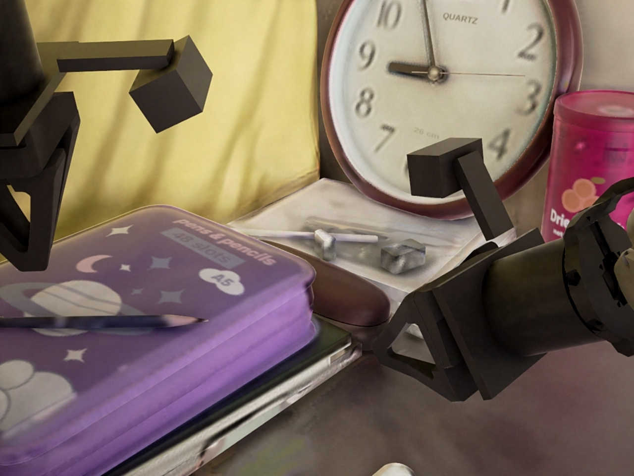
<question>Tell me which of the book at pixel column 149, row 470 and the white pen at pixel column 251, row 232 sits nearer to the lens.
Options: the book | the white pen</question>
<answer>the book</answer>
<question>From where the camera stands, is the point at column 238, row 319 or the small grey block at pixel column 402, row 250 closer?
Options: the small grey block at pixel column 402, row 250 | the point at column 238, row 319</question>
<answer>the point at column 238, row 319</answer>
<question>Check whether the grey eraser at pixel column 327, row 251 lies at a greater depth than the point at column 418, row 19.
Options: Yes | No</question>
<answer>No</answer>
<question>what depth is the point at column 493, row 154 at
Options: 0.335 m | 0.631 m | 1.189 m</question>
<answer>0.631 m</answer>
